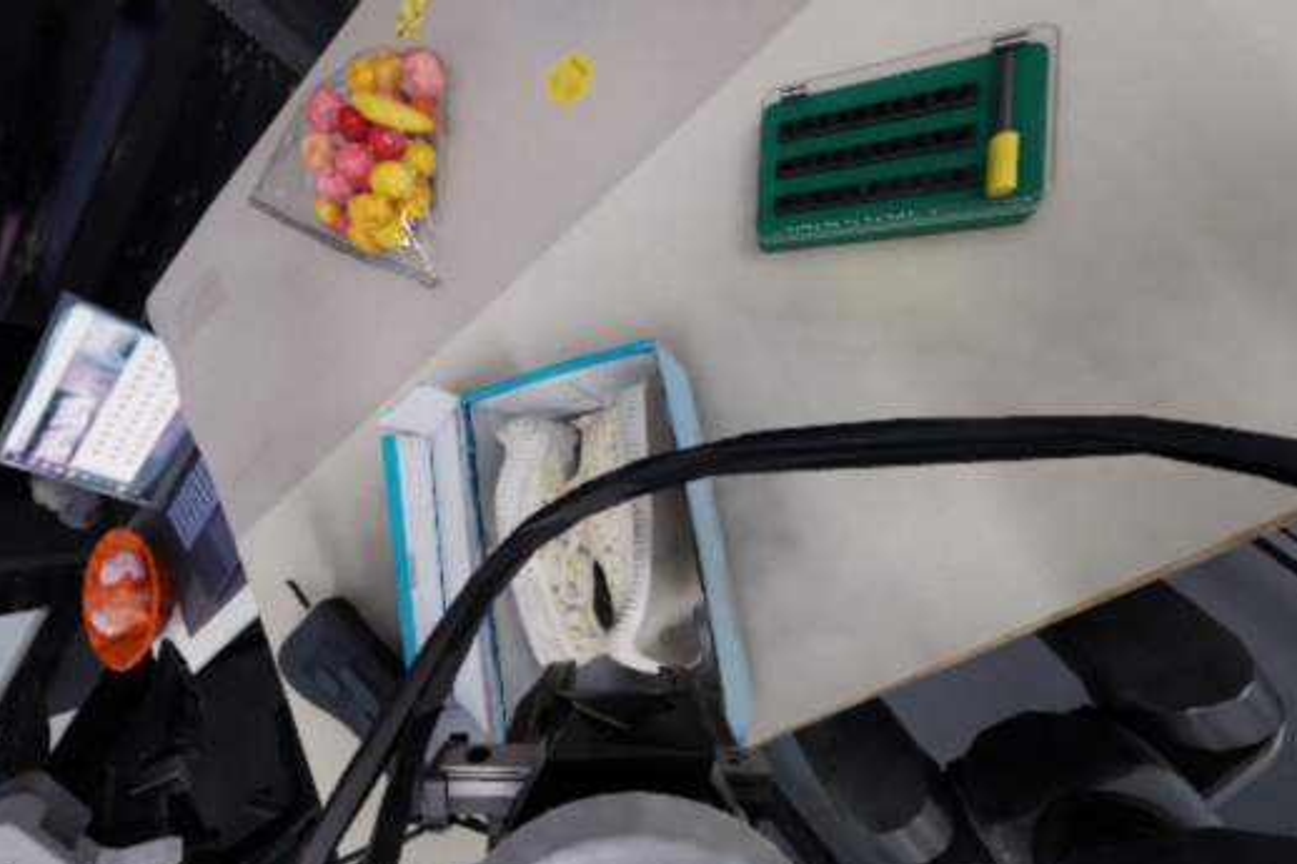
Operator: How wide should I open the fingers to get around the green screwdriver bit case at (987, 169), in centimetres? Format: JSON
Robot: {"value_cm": 10.4}
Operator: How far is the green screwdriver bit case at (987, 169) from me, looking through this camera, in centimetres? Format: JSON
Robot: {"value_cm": 25.9}
